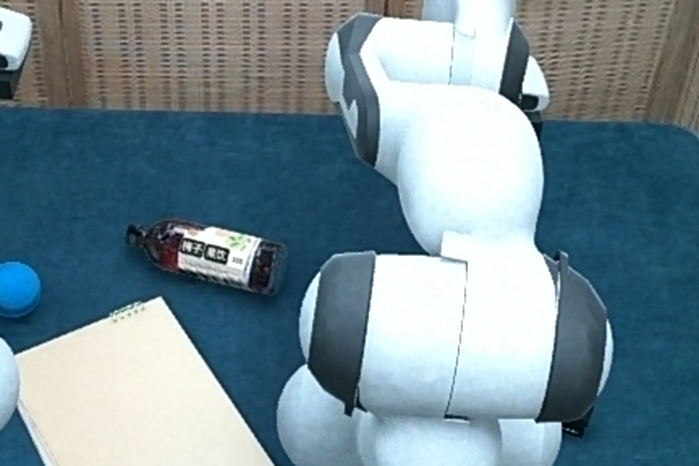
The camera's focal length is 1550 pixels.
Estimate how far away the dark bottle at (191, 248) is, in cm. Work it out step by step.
Actual span ≈ 19.1 cm
Edges: (137, 236), (284, 271)
Span in pixels = sqrt((284 - 137)^2 + (271 - 236)^2) = 151 px
Distance from the camera = focal length * actual span / span in pixels = 1550 * 19.1 / 151 = 196.1 cm
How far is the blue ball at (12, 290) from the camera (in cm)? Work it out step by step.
Actual span ≈ 6.6 cm
Edges: (12, 262), (12, 317)
Span in pixels = 317 - 262 = 55 px
Distance from the camera = focal length * actual span / span in pixels = 1550 * 6.6 / 55 = 186.0 cm
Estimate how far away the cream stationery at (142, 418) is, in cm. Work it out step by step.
Actual span ≈ 22.4 cm
Edges: (45, 465), (218, 382)
Span in pixels = sqrt((218 - 45)^2 + (465 - 382)^2) = 192 px
Distance from the camera = focal length * actual span / span in pixels = 1550 * 22.4 / 192 = 180.8 cm
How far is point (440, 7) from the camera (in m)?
1.445
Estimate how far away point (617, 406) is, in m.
1.833
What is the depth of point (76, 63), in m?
2.446
